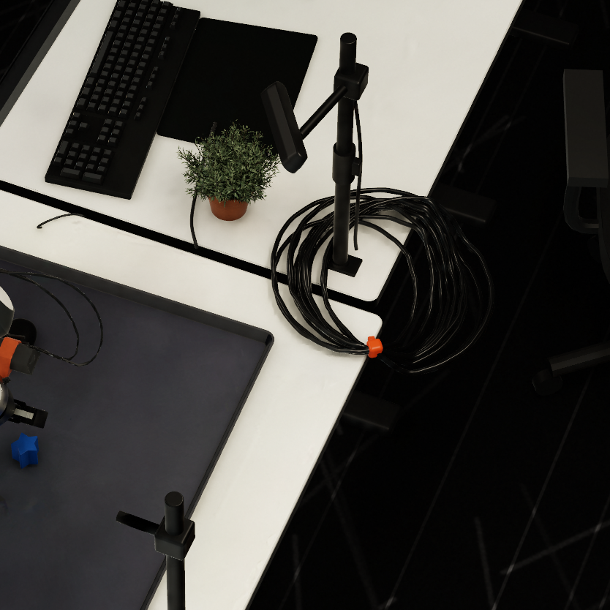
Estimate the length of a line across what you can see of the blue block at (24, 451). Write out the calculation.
Real size ≈ 5.2 cm
Edges: (23, 433), (26, 465)
Size in the image = √((26 - 23)² + (465 - 433)²) = 32 px
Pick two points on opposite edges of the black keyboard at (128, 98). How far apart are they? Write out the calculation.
Real size ≈ 15.8 cm
Edges: (83, 81), (163, 112)
Size in the image = √((163 - 83)² + (112 - 81)²) = 86 px
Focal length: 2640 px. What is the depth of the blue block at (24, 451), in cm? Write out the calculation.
Depth = focal length · real size / size in the image = 2640 · 5.2 / 32 = 429.0 cm
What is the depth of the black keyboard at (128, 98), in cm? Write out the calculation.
Depth = focal length · real size / size in the image = 2640 · 15.8 / 86 = 485.0 cm
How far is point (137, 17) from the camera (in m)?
4.79
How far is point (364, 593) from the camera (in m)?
4.94
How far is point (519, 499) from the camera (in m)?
5.08
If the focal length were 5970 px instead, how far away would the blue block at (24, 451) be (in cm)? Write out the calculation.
Depth = focal length · real size / size in the image = 5970 · 5.2 / 32 = 970.1 cm
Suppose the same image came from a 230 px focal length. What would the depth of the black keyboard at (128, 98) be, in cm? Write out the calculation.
Depth = focal length · real size / size in the image = 230 · 15.8 / 86 = 42.3 cm
